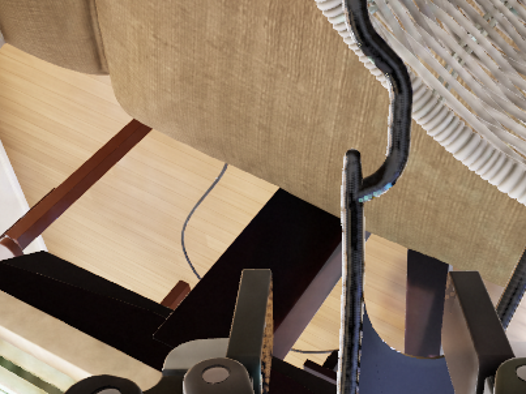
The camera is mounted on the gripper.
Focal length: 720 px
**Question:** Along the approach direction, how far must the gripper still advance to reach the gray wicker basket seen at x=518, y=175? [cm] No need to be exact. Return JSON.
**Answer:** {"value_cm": 7}

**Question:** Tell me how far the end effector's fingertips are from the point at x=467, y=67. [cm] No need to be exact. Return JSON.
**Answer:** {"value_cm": 12}

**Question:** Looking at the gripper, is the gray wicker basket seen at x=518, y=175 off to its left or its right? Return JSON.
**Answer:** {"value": "right"}

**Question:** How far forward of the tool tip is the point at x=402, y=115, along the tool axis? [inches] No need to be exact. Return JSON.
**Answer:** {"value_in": 2}

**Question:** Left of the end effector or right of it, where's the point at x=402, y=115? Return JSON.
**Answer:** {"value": "right"}

